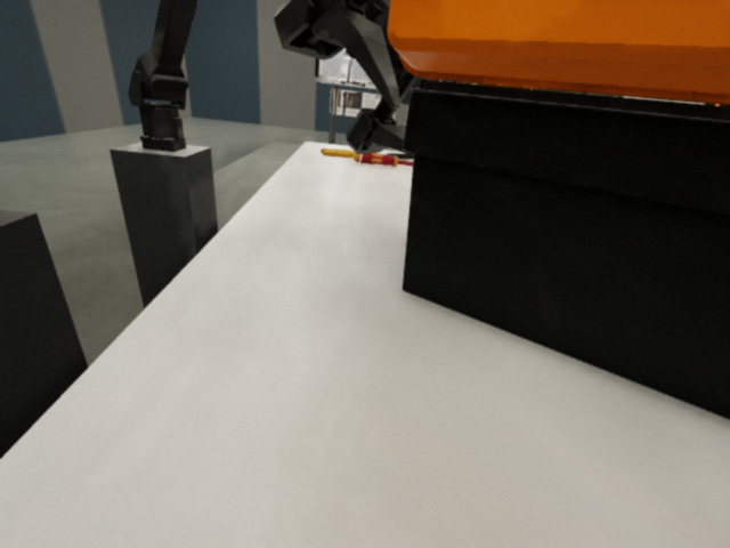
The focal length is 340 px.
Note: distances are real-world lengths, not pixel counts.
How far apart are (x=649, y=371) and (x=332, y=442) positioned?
19.3 centimetres

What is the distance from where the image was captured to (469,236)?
0.236 meters

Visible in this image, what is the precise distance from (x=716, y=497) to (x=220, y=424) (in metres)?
0.225

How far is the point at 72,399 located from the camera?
162 mm

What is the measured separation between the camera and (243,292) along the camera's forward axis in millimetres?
260

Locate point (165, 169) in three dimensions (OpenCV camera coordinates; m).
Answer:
(-0.395, -0.207, 0.684)

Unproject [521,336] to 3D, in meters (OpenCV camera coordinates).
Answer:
(0.110, 0.044, 0.243)

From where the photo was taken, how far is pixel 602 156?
0.572 feet

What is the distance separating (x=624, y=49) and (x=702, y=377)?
0.595 ft

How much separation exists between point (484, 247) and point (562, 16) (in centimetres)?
13.0

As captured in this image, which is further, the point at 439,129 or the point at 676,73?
the point at 439,129

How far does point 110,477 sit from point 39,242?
13.86 inches

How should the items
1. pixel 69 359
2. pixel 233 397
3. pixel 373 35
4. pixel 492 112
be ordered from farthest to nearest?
1. pixel 69 359
2. pixel 373 35
3. pixel 492 112
4. pixel 233 397

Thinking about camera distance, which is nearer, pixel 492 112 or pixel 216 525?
pixel 216 525

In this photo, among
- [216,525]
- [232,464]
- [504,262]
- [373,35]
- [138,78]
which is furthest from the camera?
[138,78]

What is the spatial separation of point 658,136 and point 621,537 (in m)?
0.172

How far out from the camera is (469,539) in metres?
0.128

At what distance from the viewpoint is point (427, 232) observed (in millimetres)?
252

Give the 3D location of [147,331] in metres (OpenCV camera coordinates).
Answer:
(-0.132, 0.035, 0.210)

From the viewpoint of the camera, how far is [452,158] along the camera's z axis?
0.704 feet

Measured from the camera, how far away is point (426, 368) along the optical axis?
208 millimetres

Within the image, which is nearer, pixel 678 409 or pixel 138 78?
pixel 678 409

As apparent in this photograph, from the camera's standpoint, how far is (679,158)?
159mm
